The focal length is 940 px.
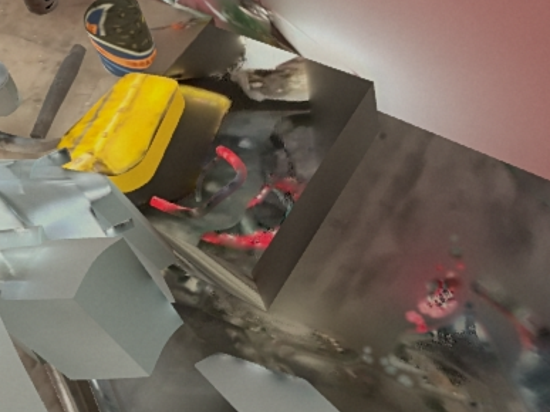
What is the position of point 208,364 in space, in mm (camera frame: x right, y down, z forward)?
(-76, 179, 1071)

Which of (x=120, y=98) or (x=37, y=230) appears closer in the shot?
(x=37, y=230)

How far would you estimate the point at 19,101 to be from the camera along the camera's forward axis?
139.7cm

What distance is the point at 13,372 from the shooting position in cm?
85.4

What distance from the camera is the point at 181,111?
1.339 meters

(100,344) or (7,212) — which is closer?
(100,344)

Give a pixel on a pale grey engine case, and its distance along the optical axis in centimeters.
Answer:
[98,314], 93.8 centimeters

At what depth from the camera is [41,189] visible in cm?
111.3

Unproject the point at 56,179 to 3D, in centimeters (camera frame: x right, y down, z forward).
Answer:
(-26.6, -3.2, 112.6)

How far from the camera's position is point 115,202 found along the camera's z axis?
111.0 cm

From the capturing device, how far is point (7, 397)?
843mm

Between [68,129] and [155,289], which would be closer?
[155,289]

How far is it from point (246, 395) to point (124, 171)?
1.216 ft

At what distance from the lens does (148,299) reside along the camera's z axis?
1.019 meters

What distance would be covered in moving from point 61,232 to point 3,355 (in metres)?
0.243

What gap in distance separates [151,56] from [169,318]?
50.1 cm

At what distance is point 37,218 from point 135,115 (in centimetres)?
26.9

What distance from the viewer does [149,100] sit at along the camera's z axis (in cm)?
131.5
